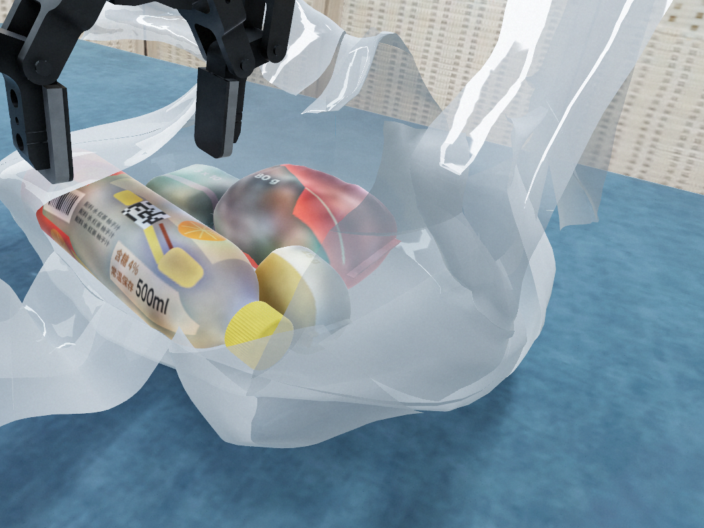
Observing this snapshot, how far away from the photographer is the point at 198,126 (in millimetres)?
257

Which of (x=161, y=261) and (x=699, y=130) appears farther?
(x=699, y=130)

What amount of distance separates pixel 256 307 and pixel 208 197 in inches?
5.64

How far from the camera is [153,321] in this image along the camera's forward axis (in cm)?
26.8

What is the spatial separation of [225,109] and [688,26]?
91.5cm

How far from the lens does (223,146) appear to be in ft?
0.82

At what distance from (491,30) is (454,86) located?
0.389ft

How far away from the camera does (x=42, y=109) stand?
0.616 ft

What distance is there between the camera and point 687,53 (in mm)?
879

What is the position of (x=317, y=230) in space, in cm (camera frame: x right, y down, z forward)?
(-2.1, -2.0, 31.3)

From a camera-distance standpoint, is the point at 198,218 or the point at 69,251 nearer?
the point at 69,251

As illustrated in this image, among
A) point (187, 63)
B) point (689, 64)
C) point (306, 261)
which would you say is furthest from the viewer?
point (187, 63)

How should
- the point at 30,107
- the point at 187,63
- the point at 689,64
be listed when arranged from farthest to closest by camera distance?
the point at 187,63 > the point at 689,64 > the point at 30,107

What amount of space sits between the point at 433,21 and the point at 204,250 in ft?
2.94

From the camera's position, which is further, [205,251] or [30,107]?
[205,251]

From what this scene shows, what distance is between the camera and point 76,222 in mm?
303

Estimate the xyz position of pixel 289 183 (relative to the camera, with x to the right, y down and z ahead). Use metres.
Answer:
(-0.040, -0.051, 0.338)

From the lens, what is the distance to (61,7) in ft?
0.55

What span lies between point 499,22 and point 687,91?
0.34 m

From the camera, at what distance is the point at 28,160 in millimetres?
195

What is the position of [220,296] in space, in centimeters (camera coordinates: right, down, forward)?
(-6.4, 1.6, 26.1)

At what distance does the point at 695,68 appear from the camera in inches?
34.74
